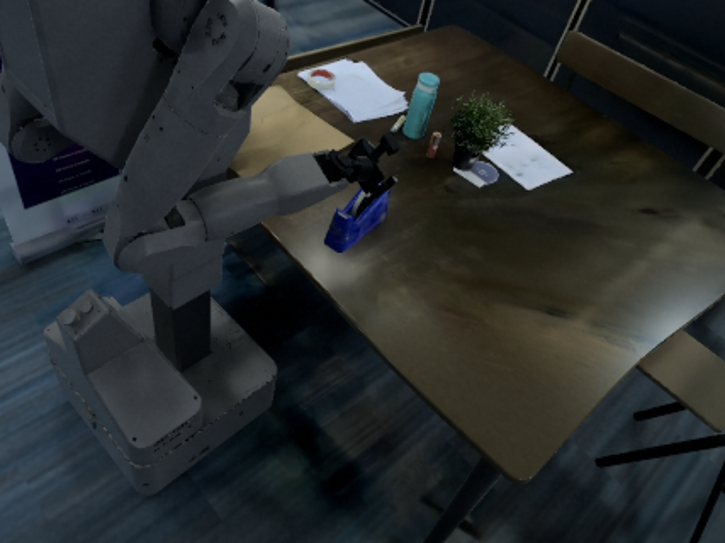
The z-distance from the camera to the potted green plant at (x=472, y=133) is one hundred sixty-six centimetres.
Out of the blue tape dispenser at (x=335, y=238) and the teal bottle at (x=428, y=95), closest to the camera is the blue tape dispenser.
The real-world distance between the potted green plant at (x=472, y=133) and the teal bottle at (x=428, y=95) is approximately twenty centimetres.
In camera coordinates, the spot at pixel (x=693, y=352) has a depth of one hundred eighty-seven centimetres.
